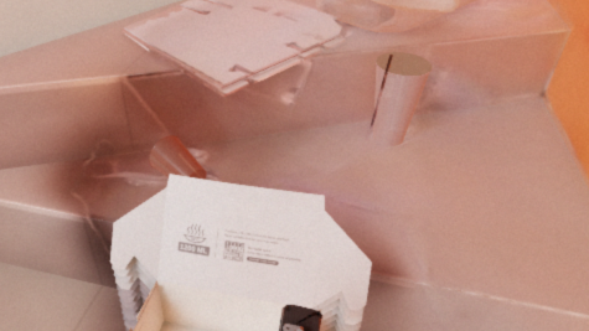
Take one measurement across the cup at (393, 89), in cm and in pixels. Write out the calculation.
Physical span: about 16.2 cm
Edge pixels: (374, 138), (408, 53)
Span in pixels = sqrt((408 - 374)^2 + (138 - 53)^2) = 92 px
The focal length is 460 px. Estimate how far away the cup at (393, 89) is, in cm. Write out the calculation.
Depth = focal length * physical span / span in pixels = 460 * 16.2 / 92 = 81.0 cm
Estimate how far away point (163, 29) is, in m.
0.856
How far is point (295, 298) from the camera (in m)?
0.500
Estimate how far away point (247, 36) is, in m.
0.828
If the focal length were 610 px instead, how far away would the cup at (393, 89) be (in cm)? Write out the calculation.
Depth = focal length * physical span / span in pixels = 610 * 16.2 / 92 = 107.4 cm
